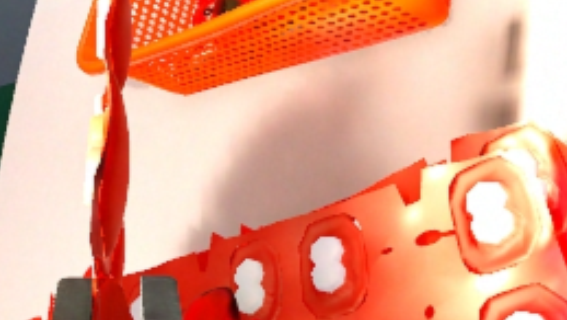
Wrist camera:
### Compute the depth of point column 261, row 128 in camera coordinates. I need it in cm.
51.1 centimetres

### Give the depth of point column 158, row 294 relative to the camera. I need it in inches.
6.0 inches

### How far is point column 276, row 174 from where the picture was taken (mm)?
483 millimetres

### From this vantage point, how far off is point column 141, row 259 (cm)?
52.2 centimetres

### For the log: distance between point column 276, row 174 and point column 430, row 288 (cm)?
18.8 centimetres

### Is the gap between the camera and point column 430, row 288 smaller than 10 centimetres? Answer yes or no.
no

